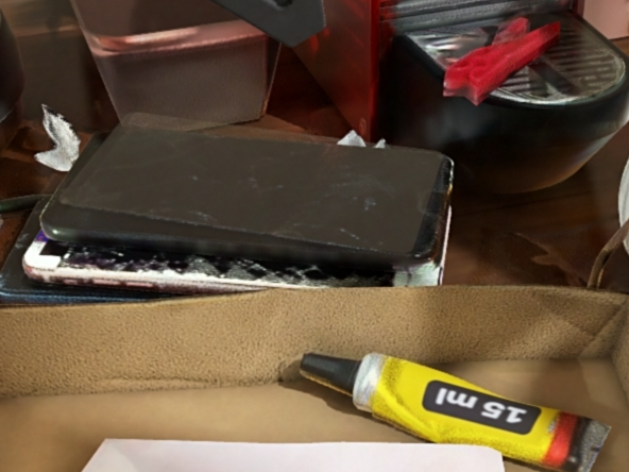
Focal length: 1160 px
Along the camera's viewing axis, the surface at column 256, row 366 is 0.401 m out.
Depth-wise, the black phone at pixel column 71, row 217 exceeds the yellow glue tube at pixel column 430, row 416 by 0.081 m.
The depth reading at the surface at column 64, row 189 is 0.466 m.
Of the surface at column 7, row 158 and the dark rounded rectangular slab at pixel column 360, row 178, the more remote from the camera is the surface at column 7, row 158.
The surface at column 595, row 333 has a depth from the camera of 0.397 m.
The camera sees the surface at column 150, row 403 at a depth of 0.398 m.
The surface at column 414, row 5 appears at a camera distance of 0.509 m.
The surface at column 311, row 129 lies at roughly 0.563 m from the camera.
